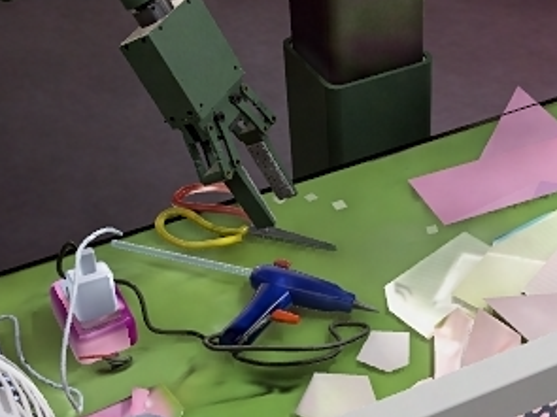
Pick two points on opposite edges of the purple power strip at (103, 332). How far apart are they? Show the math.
Actual size ~ 6.3 cm
Endpoints: (72, 348), (133, 318)
Size in pixels = sqrt((133 - 72)**2 + (348 - 318)**2) = 68 px
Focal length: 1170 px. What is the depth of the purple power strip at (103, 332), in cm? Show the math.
Depth = focal length * actual size / size in pixels = 1170 * 6.3 / 68 = 108.4 cm
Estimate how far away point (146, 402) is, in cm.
103.6
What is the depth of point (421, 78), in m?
1.425
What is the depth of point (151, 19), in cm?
108.1
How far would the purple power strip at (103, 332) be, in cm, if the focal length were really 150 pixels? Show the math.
Depth = focal length * actual size / size in pixels = 150 * 6.3 / 68 = 13.9 cm
